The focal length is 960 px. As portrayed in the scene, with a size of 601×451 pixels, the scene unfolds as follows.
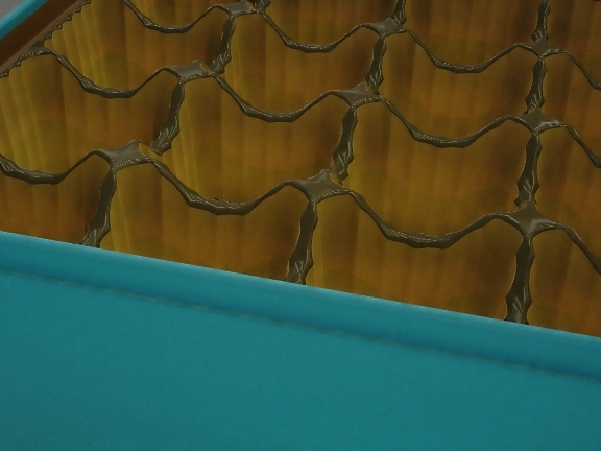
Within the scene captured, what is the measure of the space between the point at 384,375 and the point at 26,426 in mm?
75

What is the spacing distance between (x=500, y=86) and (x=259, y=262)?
9.8cm

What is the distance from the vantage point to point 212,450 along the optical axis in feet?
0.587

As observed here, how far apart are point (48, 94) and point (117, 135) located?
2.1cm

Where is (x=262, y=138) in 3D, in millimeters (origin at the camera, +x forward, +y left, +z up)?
(244, 10, 22)

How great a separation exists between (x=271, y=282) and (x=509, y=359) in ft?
0.131

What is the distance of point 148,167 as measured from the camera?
0.206 meters

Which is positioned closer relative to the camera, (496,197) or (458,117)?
(496,197)

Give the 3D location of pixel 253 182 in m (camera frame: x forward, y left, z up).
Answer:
(0.252, 0.012, 0.011)

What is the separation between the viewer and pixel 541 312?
19.9cm

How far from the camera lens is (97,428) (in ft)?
0.601

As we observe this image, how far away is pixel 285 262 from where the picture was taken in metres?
0.208

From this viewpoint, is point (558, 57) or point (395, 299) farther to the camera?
point (558, 57)

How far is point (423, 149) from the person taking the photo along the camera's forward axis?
0.236 metres

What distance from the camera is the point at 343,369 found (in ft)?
0.525

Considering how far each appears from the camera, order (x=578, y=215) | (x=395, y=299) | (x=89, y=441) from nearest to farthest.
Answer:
1. (x=89, y=441)
2. (x=395, y=299)
3. (x=578, y=215)

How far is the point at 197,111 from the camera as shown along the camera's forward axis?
0.242 m

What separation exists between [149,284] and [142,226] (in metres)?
0.051

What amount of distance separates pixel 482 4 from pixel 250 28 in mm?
77

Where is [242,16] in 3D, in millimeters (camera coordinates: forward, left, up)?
(273, 17, 60)

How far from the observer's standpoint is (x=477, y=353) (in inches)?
6.04

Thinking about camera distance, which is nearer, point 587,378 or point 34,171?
point 587,378

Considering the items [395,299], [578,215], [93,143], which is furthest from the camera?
[93,143]
